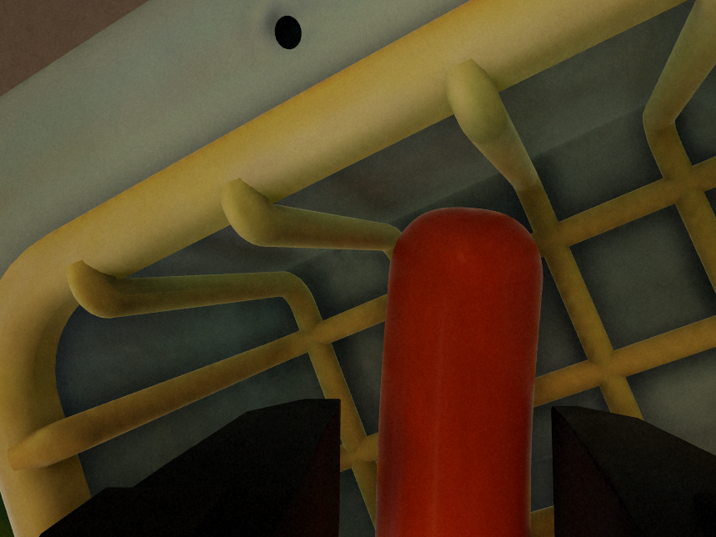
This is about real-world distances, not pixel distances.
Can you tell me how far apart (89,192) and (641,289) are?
95 millimetres

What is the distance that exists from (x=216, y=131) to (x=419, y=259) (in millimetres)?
33

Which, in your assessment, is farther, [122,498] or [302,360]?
[302,360]

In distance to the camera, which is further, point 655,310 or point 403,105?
point 655,310

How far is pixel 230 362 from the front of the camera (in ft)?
0.35

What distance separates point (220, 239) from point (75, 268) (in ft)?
0.08

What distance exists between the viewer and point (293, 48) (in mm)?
70

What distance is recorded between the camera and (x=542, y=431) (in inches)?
4.41

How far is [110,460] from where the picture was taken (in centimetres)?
9.7

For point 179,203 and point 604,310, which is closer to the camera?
point 179,203

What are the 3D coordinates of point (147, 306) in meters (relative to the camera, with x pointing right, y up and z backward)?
(-0.028, -0.005, -0.080)

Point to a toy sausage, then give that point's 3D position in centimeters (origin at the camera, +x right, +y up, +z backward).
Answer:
(488, 286), at (1.9, -0.3, -8.0)

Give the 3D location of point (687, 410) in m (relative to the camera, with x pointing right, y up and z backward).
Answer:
(0.062, -0.027, -0.102)

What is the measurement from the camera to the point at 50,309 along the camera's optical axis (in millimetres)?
78

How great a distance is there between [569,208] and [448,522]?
6.2 centimetres

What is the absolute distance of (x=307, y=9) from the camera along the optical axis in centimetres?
6.9

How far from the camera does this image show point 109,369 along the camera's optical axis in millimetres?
103

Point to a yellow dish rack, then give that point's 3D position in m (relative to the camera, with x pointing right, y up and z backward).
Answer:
(291,140), at (-0.007, 0.014, -0.062)

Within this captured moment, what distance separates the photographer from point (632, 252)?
0.10 m
